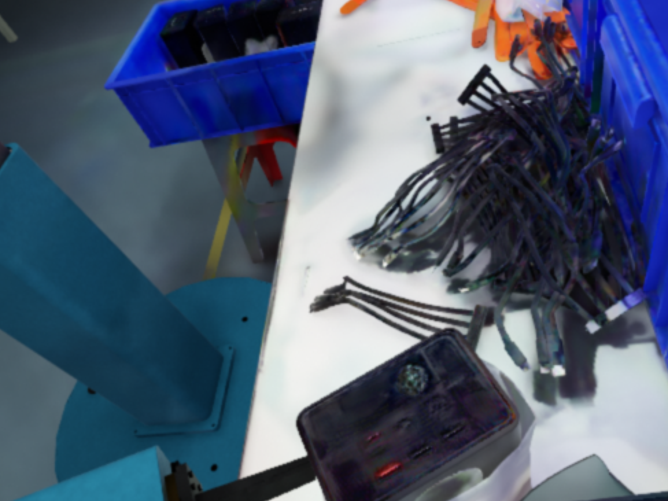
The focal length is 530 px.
**Checking: how far is the spot at pixel (545, 358) from the spot at pixel (216, 327) (m)? No need to be exact. Digits only.**
0.9

**How far from the camera would you say the spot at pixel (196, 390) is (m)? No need to be exact. Digits only.**
1.0

**Range to the spot at pixel (220, 7) (m)? No need to be exact. Digits only.**
1.4

**Estimate how far from the lens the spot at pixel (166, 48) is. In m, please. No need to be exact. Digits only.**
1.4

**Distance between the spot at pixel (189, 302) and the spot at pixel (196, 390) please
In m, please. No need to be exact. Digits only.**
0.3

**At what distance from the camera does the spot at pixel (194, 43) appear (m)? No need to be exact. Digits only.**
1.4

**which is nearer, the spot at pixel (545, 358) or the spot at pixel (216, 327)**
spot at pixel (545, 358)

**Find the depth of the spot at pixel (189, 302). In m, please. No need to be exact. Digits only.**
1.2

